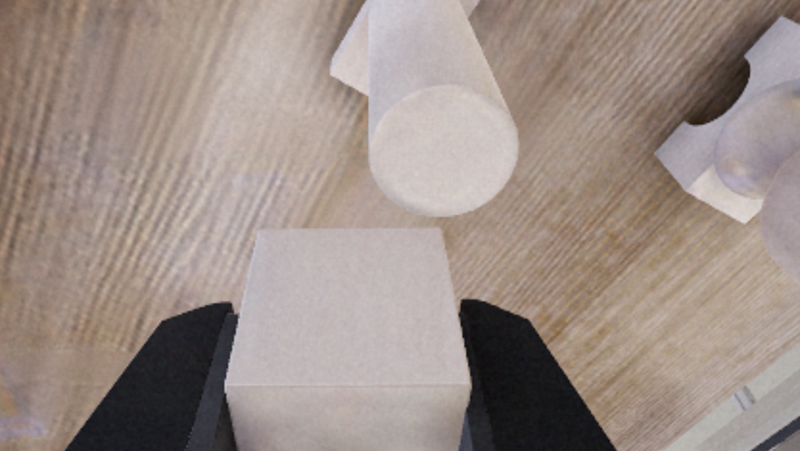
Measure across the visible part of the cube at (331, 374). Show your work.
Actual size ≈ 2.9 cm
Endpoints: (226, 374), (469, 374)
Apparent size = 469 − 226 = 243 px
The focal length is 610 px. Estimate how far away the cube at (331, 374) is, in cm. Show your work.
Depth = focal length × actual size / apparent size = 610 × 2.9 / 243 = 7.3 cm
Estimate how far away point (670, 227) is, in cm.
26.1
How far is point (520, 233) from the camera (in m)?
0.263
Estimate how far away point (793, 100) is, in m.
0.188
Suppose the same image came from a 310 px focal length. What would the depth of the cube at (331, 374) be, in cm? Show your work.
Depth = focal length × actual size / apparent size = 310 × 2.9 / 243 = 3.7 cm
